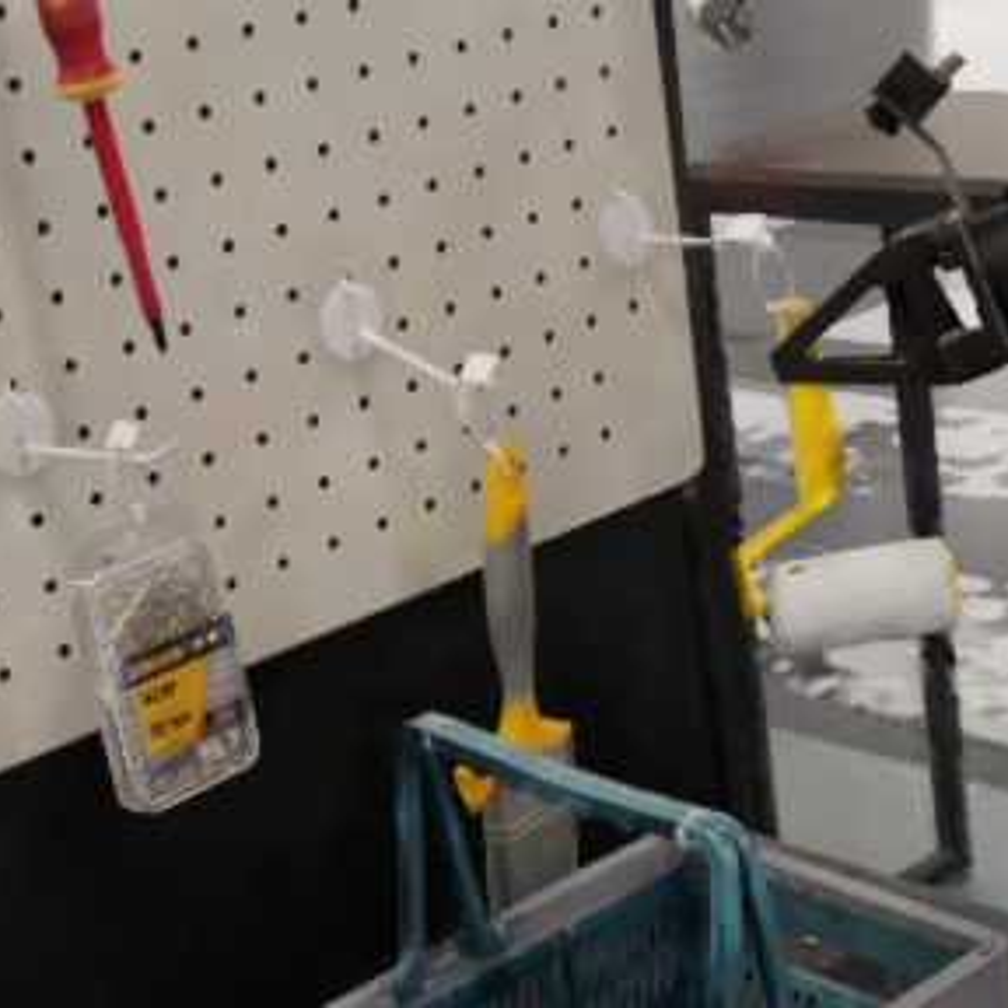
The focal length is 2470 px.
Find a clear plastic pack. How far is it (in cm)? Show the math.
Pixel: (180, 656)
Opposite edges: (112, 459), (195, 793)
Apparent size = sqrt((195 - 112)^2 + (793 - 459)^2) = 344 px
Actual size: about 14.0 cm
Depth = focal length * actual size / apparent size = 2470 * 14.0 / 344 = 100.5 cm
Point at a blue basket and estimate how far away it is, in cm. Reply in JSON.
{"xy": [964, 953], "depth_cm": 101.5}
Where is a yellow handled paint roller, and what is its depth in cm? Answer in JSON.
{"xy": [799, 621], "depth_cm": 111.0}
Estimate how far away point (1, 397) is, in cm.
99.7
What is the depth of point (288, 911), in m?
1.219
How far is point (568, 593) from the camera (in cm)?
130.5
